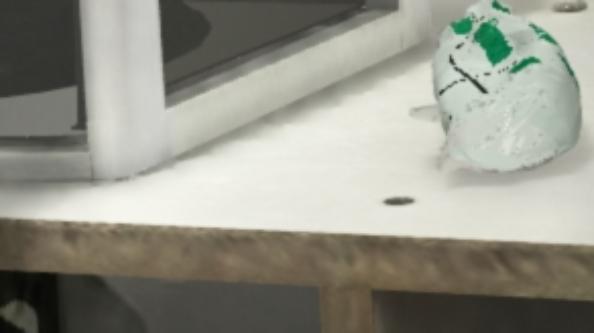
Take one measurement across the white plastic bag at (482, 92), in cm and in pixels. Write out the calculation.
True size ≈ 3.8 cm
Endpoints: (427, 121), (563, 51)
Apparent size = √((563 − 427)² + (121 − 51)²) = 153 px
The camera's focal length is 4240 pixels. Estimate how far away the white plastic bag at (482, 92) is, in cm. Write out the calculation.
Depth = focal length × true size / apparent size = 4240 × 3.8 / 153 = 105.3 cm
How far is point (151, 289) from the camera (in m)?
2.25
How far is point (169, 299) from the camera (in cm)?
224.4
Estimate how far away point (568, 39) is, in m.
1.16
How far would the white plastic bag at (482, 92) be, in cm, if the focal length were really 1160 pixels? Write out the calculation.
Depth = focal length × true size / apparent size = 1160 × 3.8 / 153 = 28.8 cm
